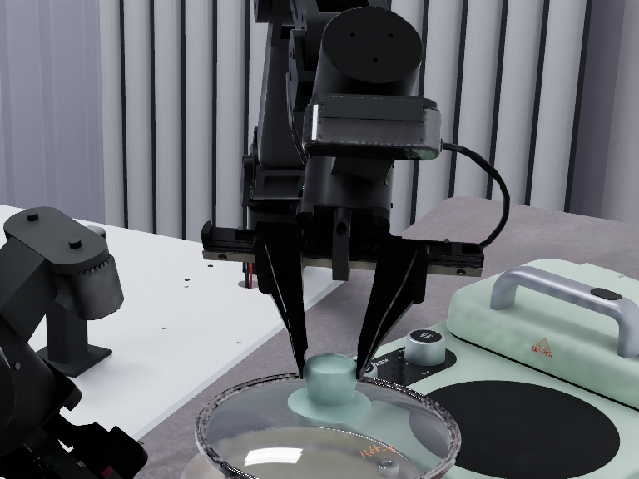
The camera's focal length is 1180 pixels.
Depth of the surface at 309,91 from the viewer (inches)? Format: JSON -> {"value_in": 31.2}
Tell me if the surface at 601,432 is beyond 50 inches from the camera. Format: JSON -> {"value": false}
how far away is the surface at 151,441 from the camera in this shot
Measure in inches. Format: JSON -> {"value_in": 37.5}
Please tell me the depth of the surface at 281,360 as seen from the camera. Measure in inches. Format: JSON -> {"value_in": 43.4}
Tell me whether the surface at 409,46 is closer to the camera than the surface at 101,31. Format: JSON -> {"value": true}
Give an estimate of the distance between the surface at 101,31 and the surface at 601,432. Measure in inches. Format: JSON -> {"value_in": 72.9}
How far is the surface at 409,46 away from the surface at 151,441 (inches)? Format: JSON -> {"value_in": 16.2}
